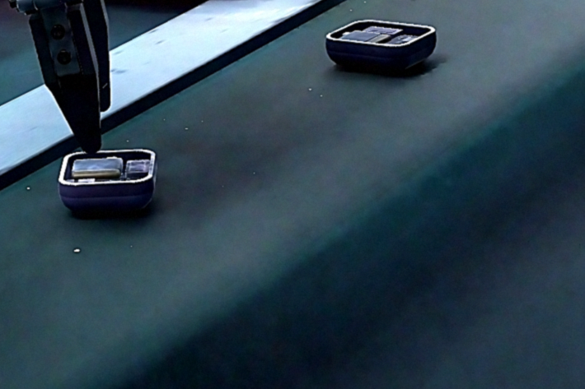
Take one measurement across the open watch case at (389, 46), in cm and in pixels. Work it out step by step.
Actual size ≈ 5.0 cm
Endpoints: (325, 39), (433, 51)
Apparent size = √((433 − 325)² + (51 − 39)²) = 109 px
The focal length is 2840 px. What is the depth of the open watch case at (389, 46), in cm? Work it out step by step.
Distance from the camera = focal length × actual size / apparent size = 2840 × 5.0 / 109 = 130.3 cm
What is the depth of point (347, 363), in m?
0.96
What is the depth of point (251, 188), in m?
1.15
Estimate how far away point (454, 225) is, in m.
1.09
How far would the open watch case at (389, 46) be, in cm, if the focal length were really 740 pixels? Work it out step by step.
Distance from the camera = focal length × actual size / apparent size = 740 × 5.0 / 109 = 33.9 cm
